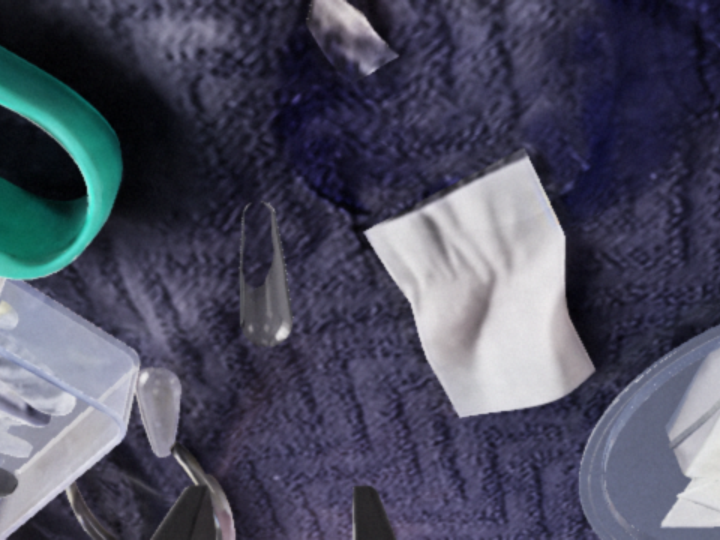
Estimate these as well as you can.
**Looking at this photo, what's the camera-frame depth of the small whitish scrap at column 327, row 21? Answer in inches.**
About 4.8 inches

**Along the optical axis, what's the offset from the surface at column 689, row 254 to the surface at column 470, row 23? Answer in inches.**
About -1.2 inches

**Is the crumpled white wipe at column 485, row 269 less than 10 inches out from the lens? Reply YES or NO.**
YES

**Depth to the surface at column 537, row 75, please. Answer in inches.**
About 5.2 inches

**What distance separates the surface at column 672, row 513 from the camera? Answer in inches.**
About 7.8 inches

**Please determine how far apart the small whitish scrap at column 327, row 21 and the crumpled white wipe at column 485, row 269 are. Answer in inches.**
About 2.4 inches

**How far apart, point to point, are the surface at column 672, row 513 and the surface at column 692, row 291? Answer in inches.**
About 2.7 inches

